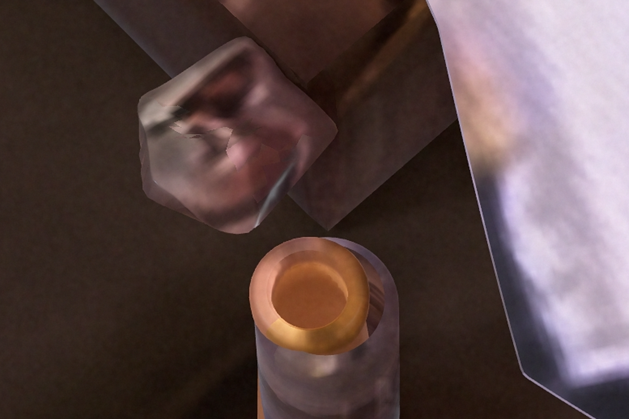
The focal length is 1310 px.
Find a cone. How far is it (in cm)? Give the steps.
Pixel: (295, 294)
Endpoints: (257, 359), (399, 357)
Size in the image = √((399 − 257)² + (359 − 357)²) = 142 px
Real size ≈ 3.1 cm
Distance from the camera = focal length × real size / size in the image = 1310 × 3.1 / 142 = 28.6 cm
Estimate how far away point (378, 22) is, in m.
0.290
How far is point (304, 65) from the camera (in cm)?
28.9
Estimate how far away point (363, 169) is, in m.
0.355
